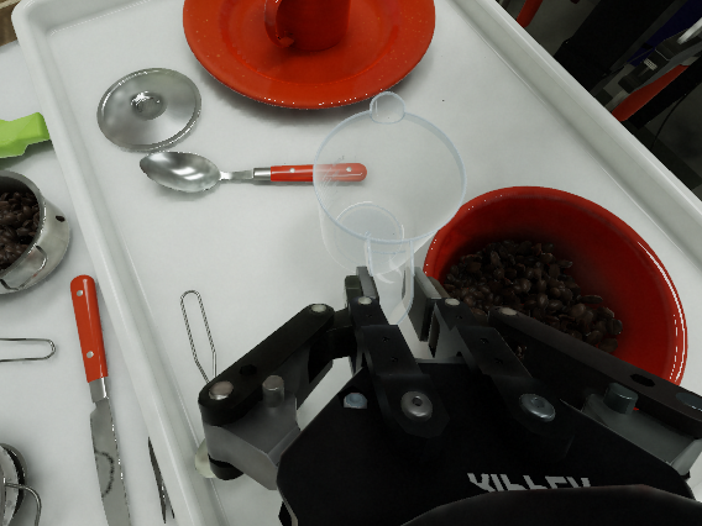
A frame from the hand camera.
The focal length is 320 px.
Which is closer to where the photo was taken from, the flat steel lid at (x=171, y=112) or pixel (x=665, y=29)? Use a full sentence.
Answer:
The flat steel lid at (x=171, y=112) and pixel (x=665, y=29) differ in depth, and the closer of them is the flat steel lid at (x=171, y=112).
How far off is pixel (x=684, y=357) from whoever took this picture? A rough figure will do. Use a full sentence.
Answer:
From where the picture was taken, pixel (x=684, y=357) is about 21cm away.
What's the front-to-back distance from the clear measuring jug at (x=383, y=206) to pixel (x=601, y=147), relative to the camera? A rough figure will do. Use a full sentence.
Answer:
Relative to the clear measuring jug at (x=383, y=206), pixel (x=601, y=147) is further back by 6cm.
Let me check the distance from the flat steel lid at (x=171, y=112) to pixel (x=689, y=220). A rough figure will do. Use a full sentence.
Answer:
Measured in 3D, the distance from the flat steel lid at (x=171, y=112) to pixel (x=689, y=220) is 46cm.
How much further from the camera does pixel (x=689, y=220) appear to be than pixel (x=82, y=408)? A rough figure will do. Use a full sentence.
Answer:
Along the viewing axis, pixel (x=689, y=220) lies beyond pixel (x=82, y=408) by 8cm.
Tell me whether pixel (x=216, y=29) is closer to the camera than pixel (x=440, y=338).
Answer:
no
